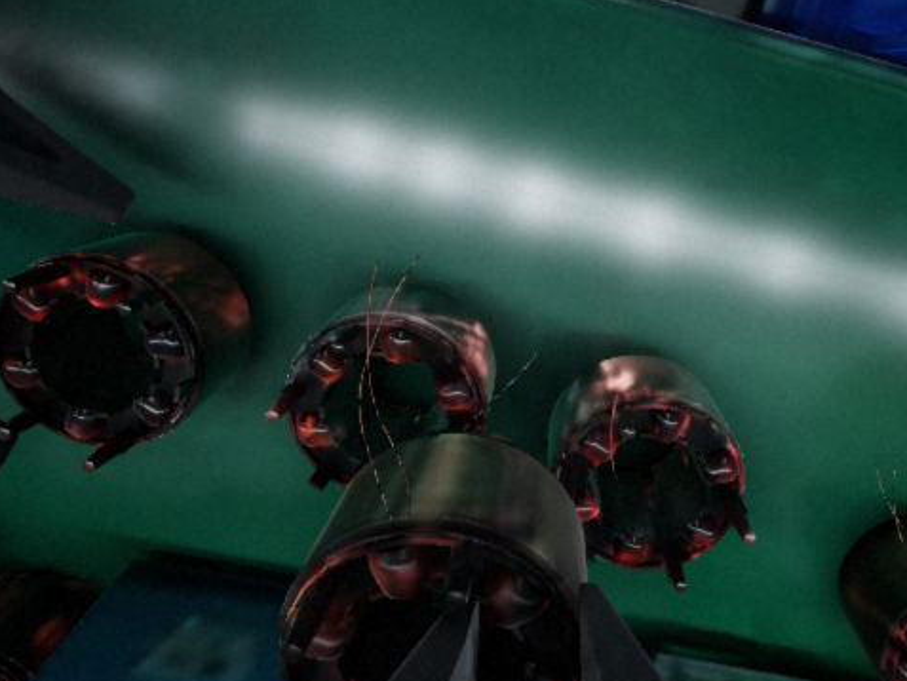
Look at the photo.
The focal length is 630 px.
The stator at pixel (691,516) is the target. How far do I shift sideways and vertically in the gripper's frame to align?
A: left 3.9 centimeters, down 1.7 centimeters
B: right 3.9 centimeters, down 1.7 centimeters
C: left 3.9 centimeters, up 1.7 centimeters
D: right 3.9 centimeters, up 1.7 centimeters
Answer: B
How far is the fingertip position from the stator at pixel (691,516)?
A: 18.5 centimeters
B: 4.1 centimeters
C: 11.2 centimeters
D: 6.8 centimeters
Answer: D
